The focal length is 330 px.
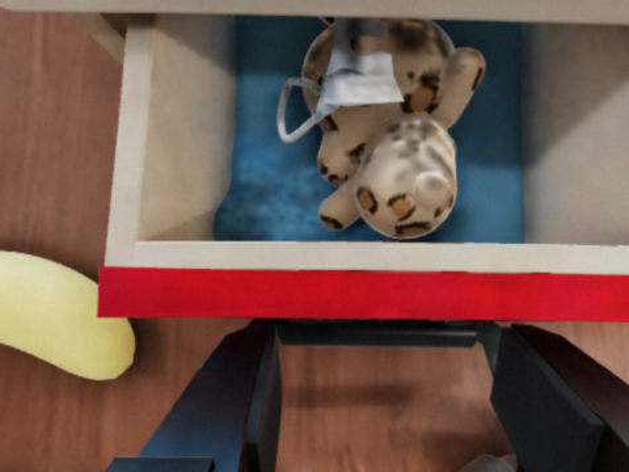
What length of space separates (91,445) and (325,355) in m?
0.104

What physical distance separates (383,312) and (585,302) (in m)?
0.038

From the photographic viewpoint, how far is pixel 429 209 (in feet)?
0.260

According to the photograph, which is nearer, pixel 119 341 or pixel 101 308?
pixel 101 308

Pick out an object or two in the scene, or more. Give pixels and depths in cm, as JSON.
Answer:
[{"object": "yellow banana", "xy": [47, 323], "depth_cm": 12.8}, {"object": "plush leopard", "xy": [414, 95], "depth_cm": 8.4}]

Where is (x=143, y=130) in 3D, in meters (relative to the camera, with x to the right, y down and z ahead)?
(-0.034, -0.021, 0.071)

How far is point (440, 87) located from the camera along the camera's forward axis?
0.084 metres

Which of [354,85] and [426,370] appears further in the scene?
[426,370]

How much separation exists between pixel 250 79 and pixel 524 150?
0.326 feet

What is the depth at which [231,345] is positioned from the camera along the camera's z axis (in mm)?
73

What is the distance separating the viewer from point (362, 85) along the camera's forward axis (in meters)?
0.077

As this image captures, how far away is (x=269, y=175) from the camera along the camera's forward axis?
4.58 inches

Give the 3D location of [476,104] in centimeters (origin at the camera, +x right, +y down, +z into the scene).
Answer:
(5.7, -4.6, 11.1)

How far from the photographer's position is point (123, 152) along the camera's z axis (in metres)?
0.071

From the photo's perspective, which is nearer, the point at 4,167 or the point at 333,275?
the point at 333,275

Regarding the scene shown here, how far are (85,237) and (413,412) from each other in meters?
0.163

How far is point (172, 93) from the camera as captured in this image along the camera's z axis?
0.081 meters

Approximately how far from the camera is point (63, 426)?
0.500 ft
